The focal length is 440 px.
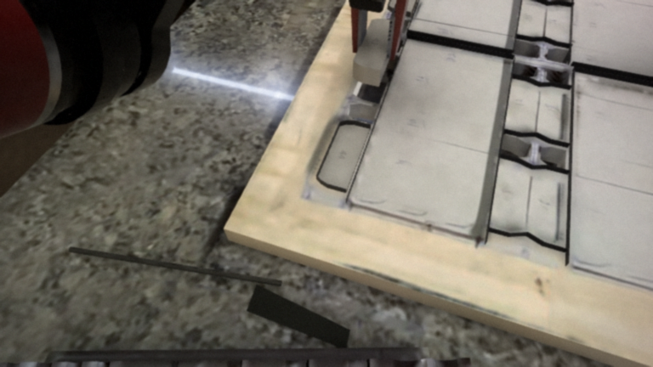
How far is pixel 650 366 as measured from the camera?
262 mm

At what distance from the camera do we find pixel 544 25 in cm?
44.6

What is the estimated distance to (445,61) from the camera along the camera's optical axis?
41.7 cm

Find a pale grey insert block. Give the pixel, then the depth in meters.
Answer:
(332, 171), 0.346 meters

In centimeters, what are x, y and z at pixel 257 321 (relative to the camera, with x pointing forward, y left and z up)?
(29.8, 4.7, -9.3)

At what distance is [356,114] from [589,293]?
22.5 centimetres

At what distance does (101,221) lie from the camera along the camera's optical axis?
1.129 ft

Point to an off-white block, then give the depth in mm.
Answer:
(366,59), 367 mm

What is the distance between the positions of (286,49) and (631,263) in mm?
350

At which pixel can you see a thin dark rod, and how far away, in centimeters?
(124, 256), 32.1 centimeters

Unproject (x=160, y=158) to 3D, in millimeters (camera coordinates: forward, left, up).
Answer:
(379, 142, 21)

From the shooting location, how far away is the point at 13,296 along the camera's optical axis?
311 mm

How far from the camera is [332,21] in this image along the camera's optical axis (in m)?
0.484

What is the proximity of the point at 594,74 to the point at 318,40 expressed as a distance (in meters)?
0.264

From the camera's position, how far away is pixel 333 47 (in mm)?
431

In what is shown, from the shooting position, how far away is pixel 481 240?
0.310m

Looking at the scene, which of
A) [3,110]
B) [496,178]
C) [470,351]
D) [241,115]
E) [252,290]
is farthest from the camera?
[241,115]

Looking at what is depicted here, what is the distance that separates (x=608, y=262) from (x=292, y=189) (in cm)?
22.4

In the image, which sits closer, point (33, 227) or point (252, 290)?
point (252, 290)

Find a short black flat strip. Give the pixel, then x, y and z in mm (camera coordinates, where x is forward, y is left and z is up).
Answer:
(323, 328), at (293, 2, -96)

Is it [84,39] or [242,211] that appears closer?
[84,39]
